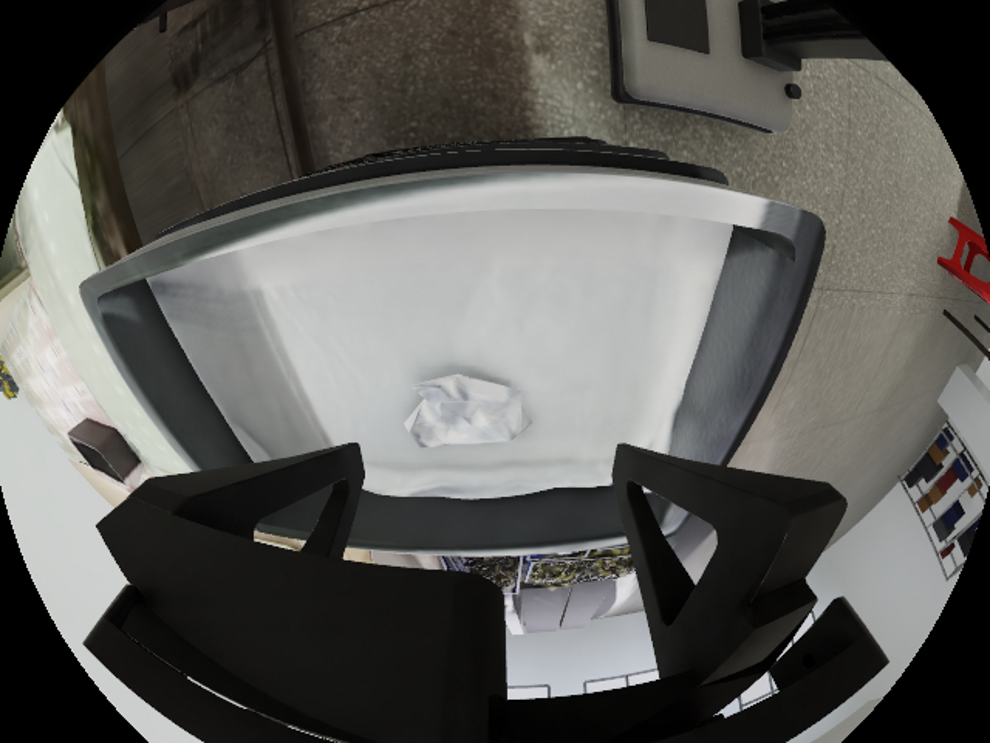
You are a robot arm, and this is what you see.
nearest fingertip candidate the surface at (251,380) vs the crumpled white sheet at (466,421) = crumpled white sheet
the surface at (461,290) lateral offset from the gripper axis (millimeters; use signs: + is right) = -19
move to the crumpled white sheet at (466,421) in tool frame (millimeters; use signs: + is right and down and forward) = [-21, 63, 157]
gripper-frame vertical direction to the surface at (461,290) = up
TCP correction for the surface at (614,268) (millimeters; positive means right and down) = [80, -63]
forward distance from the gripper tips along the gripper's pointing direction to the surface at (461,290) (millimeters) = 128
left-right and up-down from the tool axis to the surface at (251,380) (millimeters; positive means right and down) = [-222, 26]
